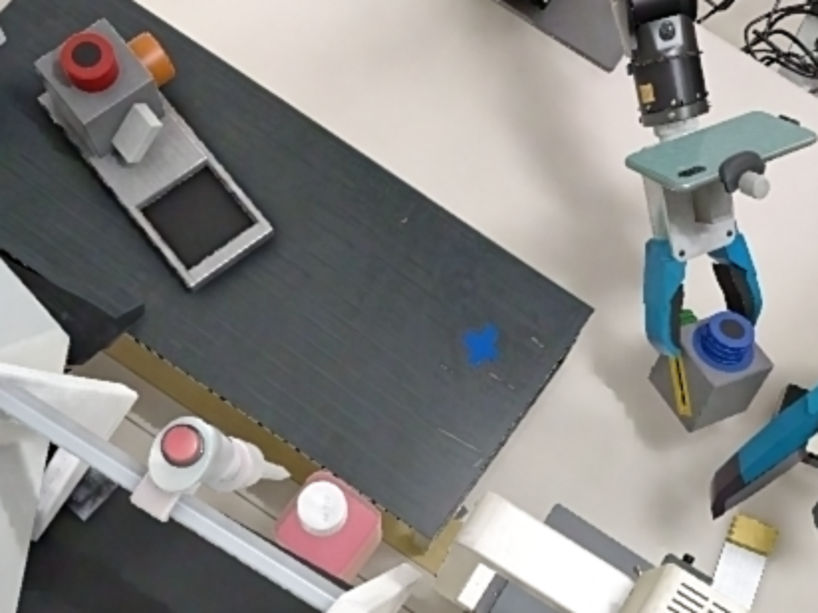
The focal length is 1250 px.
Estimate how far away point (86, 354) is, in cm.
103.3
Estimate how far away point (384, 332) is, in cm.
106.5
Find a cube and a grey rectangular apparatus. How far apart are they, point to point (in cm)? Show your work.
Cube: pixel (713, 385), depth ≈ 108.4 cm
Grey rectangular apparatus: pixel (197, 227), depth ≈ 106.7 cm
Gap in the image plane ≈ 46.3 cm
Depth gap = 108.4 - 106.7 = 1.7 cm
Total distance = sqrt(gap in the image plane^2 + depth gap^2) = sqrt(46.3^2 + 1.7^2) = 46.3 cm
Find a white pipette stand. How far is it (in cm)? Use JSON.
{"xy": [66, 423], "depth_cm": 76.6}
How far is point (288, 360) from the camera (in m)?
1.052
